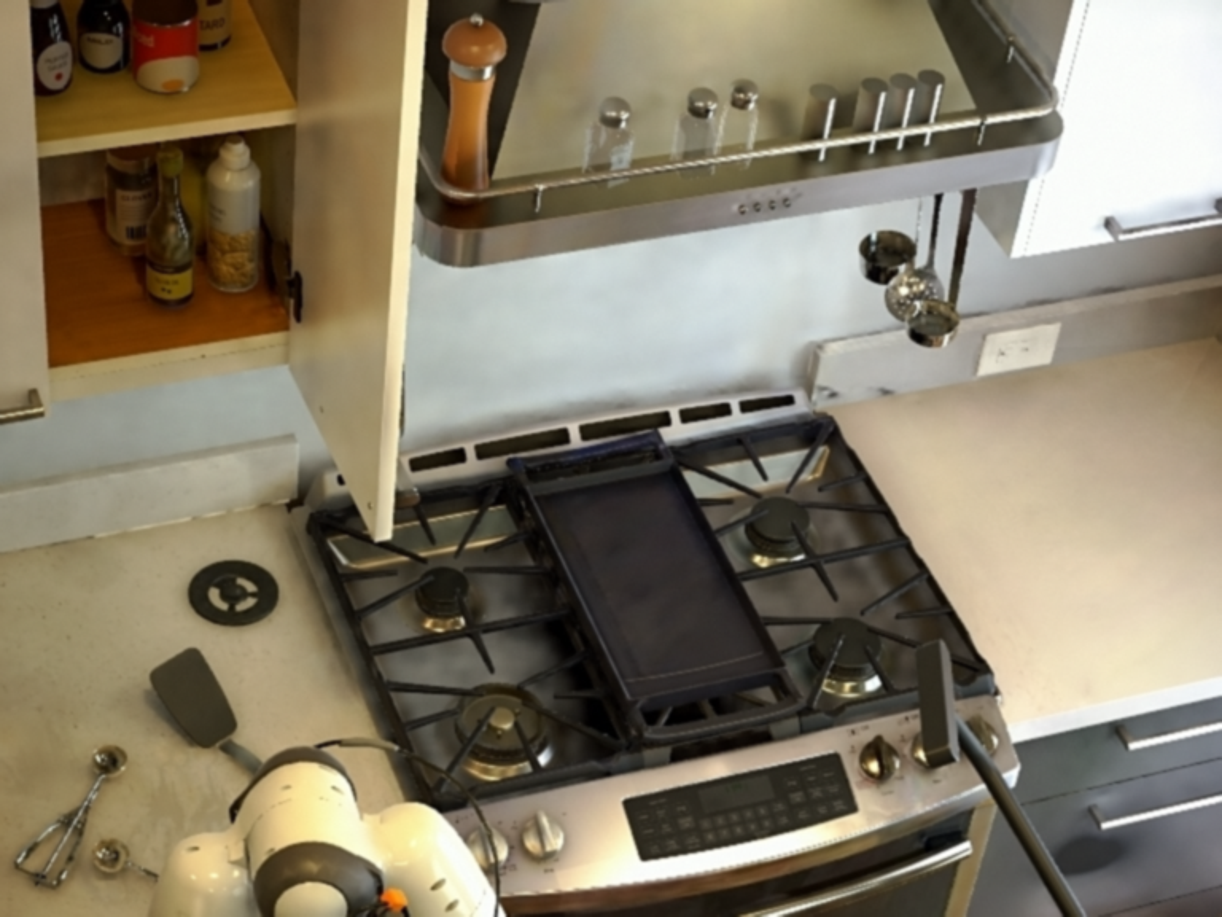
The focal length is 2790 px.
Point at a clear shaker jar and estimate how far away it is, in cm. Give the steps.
Position in the image: (603, 139)
Edge pixels: (585, 146), (632, 149)
Size in pixels = √((632 − 585)² + (149 − 146)²) = 47 px
Real size ≈ 5.0 cm
Depth = focal length × real size / size in pixels = 2790 × 5.0 / 47 = 296.8 cm
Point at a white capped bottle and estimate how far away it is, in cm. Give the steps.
Position in the image: (244, 223)
Edge pixels: (208, 225), (259, 226)
Size in pixels = √((259 − 208)² + (226 − 225)²) = 51 px
Real size ≈ 5.6 cm
Depth = focal length × real size / size in pixels = 2790 × 5.6 / 51 = 306.4 cm
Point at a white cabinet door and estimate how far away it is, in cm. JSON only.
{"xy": [358, 368], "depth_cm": 292.3}
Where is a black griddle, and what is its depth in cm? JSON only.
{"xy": [626, 530], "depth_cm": 367.8}
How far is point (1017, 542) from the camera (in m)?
3.83
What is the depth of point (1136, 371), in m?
4.13
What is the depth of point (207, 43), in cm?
300.6
